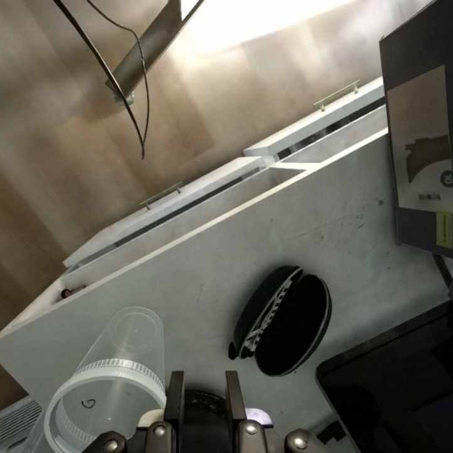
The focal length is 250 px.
How much left-right adjustment before the fingers are lined up with the surface at (238, 318)?
right: 1.8 inches
Is the surface at (238, 318) beyond where the jaws end up after a 6 inches advance along their pointing direction?
yes
